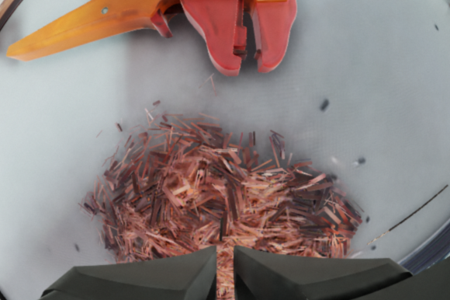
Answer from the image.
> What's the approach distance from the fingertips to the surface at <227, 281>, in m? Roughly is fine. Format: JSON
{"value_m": 0.01}
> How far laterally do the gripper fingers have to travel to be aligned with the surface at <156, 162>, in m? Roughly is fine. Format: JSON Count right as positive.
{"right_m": -0.03}
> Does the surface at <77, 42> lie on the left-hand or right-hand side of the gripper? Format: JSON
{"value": "left"}
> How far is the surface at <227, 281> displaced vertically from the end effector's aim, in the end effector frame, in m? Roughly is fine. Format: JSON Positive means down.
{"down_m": 0.02}
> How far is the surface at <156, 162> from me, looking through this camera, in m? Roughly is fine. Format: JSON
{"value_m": 0.11}
